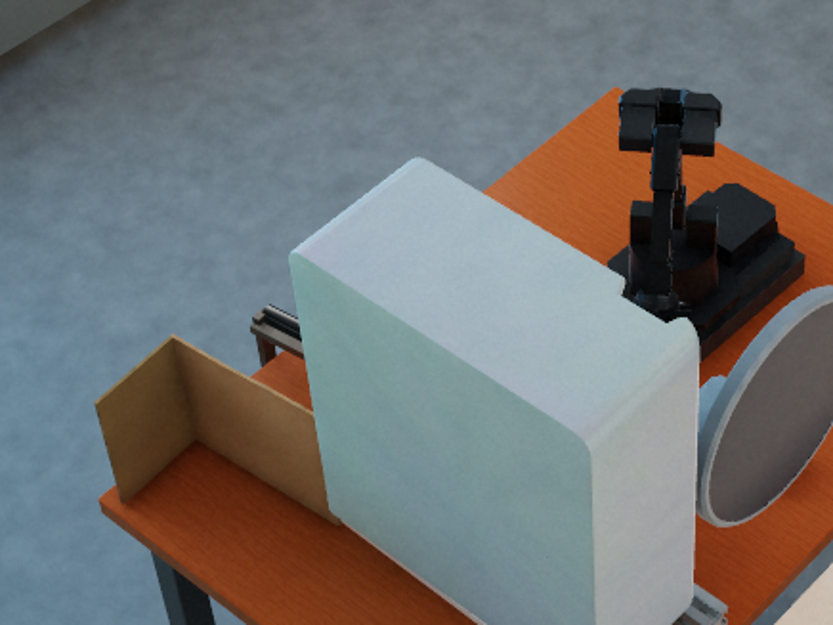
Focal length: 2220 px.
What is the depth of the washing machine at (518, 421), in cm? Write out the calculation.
Physical size ≈ 49.6 cm
Opposite edges: (288, 257), (693, 547)
Apparent size = √((693 − 288)² + (547 − 257)²) = 498 px
Depth = focal length × physical size ÷ apparent size = 2220 × 49.6 ÷ 498 = 221.1 cm
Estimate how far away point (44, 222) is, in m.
3.885
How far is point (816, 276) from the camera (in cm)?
272.5
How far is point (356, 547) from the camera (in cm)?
245.2
